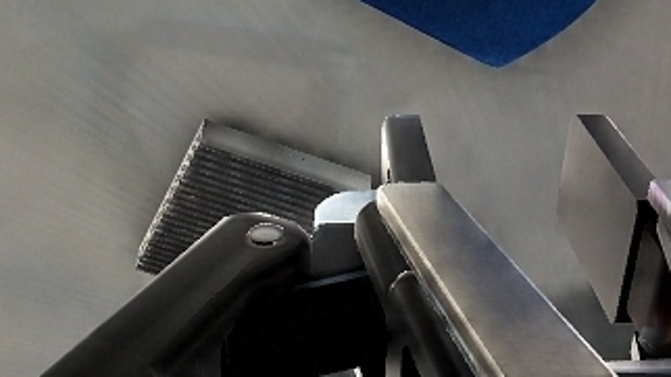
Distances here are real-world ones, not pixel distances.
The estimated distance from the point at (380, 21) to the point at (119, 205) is 127 mm.
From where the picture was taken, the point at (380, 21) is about 265 mm away.
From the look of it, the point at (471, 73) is 279 mm from the camera.
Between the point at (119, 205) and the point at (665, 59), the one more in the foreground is the point at (665, 59).
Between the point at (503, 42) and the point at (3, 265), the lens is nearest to the point at (503, 42).
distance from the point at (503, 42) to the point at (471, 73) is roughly 32 mm
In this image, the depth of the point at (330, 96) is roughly 288 mm.
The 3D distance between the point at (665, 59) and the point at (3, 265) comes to 260 mm.
